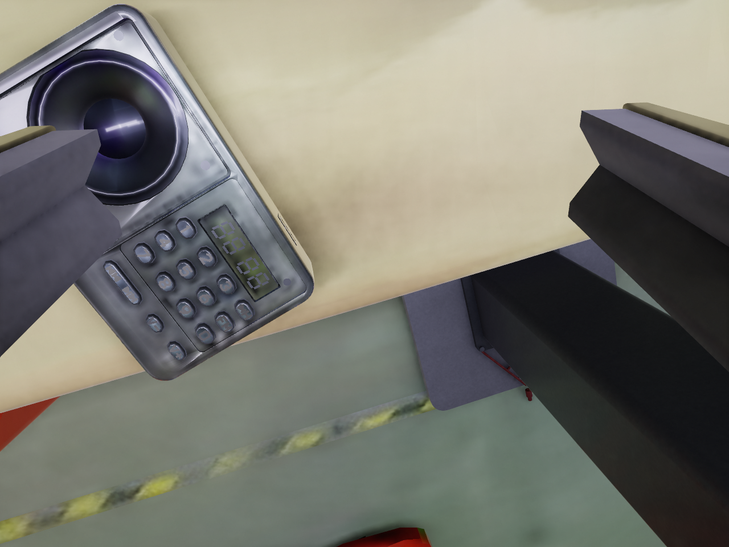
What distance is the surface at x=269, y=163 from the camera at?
213 mm.
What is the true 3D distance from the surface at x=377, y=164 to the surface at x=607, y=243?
141 mm.
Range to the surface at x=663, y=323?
707 mm.
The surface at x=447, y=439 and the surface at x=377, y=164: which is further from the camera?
The surface at x=447, y=439.
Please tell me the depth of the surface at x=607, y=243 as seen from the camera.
88 mm.
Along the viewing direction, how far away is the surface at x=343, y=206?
223 mm.
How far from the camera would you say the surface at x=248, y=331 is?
200 mm.
